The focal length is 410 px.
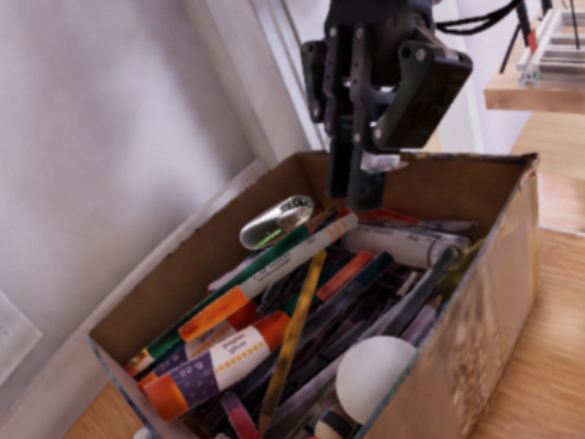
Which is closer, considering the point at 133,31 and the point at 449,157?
the point at 449,157

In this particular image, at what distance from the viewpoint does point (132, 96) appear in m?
0.359

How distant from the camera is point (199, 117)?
0.415 metres

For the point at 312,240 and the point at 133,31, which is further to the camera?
the point at 133,31

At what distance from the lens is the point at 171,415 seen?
0.202m

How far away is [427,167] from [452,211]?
37 mm

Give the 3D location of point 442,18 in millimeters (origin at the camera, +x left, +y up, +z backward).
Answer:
(-447, 644, -1111)

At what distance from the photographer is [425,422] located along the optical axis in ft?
0.466

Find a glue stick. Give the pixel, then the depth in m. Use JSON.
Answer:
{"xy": [206, 369], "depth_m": 0.216}

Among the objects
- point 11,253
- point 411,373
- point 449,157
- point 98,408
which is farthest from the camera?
point 98,408

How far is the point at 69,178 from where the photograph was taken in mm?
328

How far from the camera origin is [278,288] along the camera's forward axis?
0.828 ft

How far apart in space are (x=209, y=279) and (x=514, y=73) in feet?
2.078

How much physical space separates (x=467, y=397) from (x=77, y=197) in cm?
34.4

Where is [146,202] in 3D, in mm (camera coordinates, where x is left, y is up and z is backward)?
(145, 19, -387)

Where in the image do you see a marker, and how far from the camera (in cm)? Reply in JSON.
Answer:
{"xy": [249, 288], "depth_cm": 24.8}

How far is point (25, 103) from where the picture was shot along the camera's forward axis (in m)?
0.289

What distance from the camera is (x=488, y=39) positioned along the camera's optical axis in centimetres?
134.9

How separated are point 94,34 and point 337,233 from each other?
0.286m
